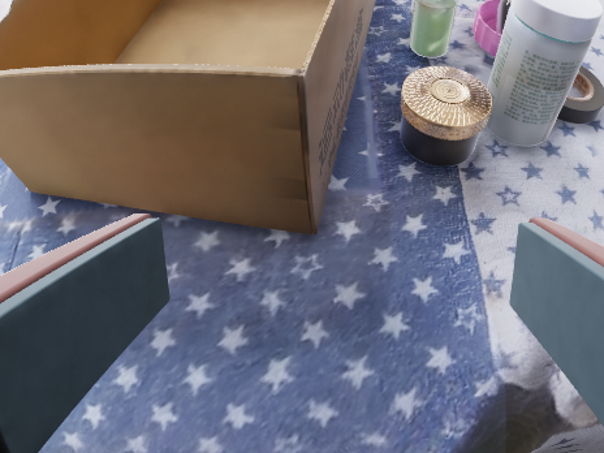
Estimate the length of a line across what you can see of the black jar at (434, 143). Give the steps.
Actual size ~ 4.4 cm
Endpoints: (399, 135), (472, 153)
Size in the image = sqrt((472 - 399)**2 + (153 - 135)**2) = 75 px
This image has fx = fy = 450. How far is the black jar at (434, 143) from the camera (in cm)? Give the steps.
Depth = focal length * actual size / size in the image = 450 * 4.4 / 75 = 26.4 cm
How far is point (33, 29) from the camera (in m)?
0.210
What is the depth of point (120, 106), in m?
0.162
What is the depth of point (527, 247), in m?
0.088
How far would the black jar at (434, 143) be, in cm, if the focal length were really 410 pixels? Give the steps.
Depth = focal length * actual size / size in the image = 410 * 4.4 / 75 = 24.1 cm
